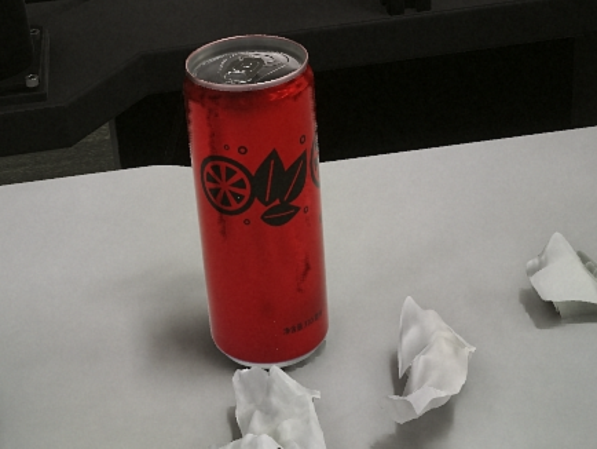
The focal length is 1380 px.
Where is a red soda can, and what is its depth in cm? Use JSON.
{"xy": [274, 251], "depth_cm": 61.1}
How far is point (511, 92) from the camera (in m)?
1.12
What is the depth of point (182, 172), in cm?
82.4
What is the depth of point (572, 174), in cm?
78.2
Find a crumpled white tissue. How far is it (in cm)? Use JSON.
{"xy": [436, 350], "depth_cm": 60.1}
